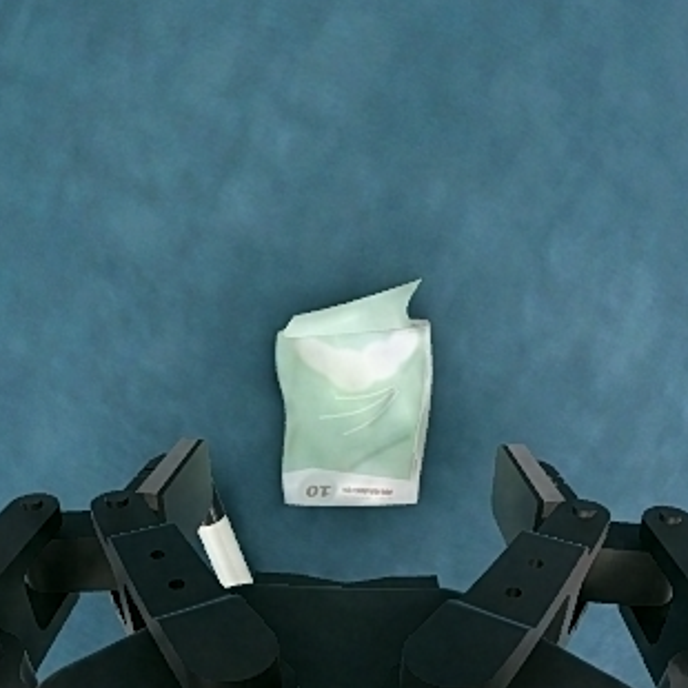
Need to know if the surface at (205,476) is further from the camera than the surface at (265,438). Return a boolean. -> False
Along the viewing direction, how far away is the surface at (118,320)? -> I'd estimate 8.5 inches.
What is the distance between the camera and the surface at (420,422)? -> It's roughly 8.1 inches from the lens.
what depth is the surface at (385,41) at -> The surface at (385,41) sits about 7.4 inches away.
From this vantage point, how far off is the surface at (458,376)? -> The camera is 8.6 inches from the surface at (458,376).
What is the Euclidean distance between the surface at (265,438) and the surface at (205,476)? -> Close to 3.3 inches.
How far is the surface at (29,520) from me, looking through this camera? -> 3.6 inches, roughly.
